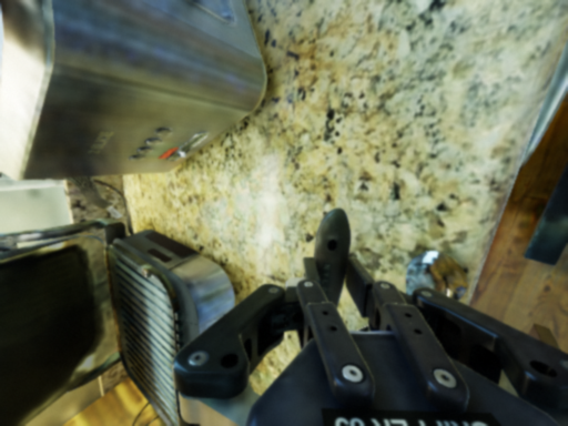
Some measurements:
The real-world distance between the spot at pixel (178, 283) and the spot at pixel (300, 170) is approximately 216 mm.
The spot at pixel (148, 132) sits 234 mm from the camera.
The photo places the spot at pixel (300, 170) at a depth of 263 mm.
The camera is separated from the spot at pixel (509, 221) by 851 mm.
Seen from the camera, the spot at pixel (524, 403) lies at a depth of 65 mm.
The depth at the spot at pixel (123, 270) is 393 mm.
